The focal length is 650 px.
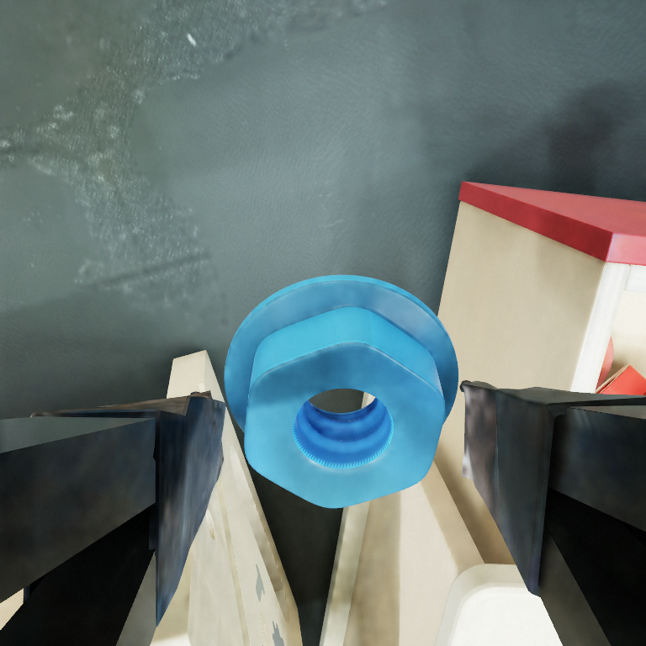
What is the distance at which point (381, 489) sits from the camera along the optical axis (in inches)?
3.60

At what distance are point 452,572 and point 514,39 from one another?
0.526 ft

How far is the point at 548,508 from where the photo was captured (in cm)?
7.7

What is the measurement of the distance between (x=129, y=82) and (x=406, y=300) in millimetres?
147

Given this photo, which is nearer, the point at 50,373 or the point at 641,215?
the point at 641,215

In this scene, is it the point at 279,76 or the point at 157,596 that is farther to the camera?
the point at 279,76

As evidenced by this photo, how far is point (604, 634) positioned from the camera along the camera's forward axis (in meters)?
0.06

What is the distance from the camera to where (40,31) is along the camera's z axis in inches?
7.46

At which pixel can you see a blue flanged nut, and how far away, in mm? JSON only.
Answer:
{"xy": [411, 343], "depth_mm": 89}

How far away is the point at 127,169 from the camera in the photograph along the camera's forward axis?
0.676 feet

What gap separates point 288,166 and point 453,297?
0.07 metres

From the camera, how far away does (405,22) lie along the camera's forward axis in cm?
20.0

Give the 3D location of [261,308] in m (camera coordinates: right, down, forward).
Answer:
(-0.009, -0.002, 0.090)

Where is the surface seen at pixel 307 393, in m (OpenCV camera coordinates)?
(-0.002, 0.009, 0.084)

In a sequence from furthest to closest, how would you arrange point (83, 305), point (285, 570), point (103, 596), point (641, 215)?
1. point (285, 570)
2. point (83, 305)
3. point (641, 215)
4. point (103, 596)

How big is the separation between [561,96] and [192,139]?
12.1 centimetres

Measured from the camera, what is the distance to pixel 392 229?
0.732ft

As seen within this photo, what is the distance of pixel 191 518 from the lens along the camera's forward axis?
0.276 ft
